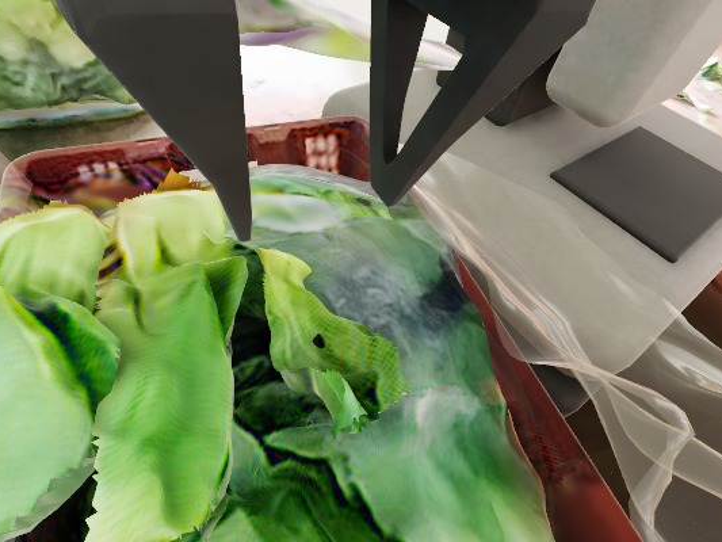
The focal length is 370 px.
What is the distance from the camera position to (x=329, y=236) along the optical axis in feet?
0.821

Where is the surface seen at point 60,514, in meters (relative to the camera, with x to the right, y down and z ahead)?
(-0.137, 0.111, 0.171)

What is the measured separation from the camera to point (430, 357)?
0.678ft

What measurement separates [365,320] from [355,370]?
3.4cm

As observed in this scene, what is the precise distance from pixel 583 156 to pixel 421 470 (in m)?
0.416

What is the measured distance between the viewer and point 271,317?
0.639 ft

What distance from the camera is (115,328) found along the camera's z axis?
141mm

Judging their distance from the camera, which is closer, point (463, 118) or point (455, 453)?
point (463, 118)

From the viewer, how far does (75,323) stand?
5.19 inches

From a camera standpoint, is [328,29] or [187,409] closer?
[187,409]

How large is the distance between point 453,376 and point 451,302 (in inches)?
1.81

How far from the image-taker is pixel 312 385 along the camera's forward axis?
0.178 m

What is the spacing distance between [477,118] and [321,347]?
0.136 m

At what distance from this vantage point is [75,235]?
0.568ft

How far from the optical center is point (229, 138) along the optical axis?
7.1cm

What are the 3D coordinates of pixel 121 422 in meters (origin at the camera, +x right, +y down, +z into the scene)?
(-0.081, 0.051, 0.126)

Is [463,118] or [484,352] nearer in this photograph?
[463,118]

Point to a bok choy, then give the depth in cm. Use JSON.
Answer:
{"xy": [178, 485], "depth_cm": 12.2}
